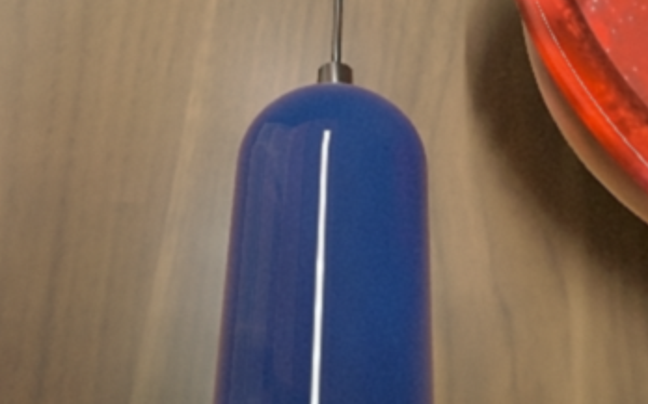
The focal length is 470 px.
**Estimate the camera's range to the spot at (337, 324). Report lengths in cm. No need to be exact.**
around 6cm

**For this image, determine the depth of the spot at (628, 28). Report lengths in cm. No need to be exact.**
around 14cm

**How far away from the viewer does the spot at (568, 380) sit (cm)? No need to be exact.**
around 11cm

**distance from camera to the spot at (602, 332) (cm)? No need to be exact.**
around 11cm

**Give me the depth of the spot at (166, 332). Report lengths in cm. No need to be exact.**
around 12cm

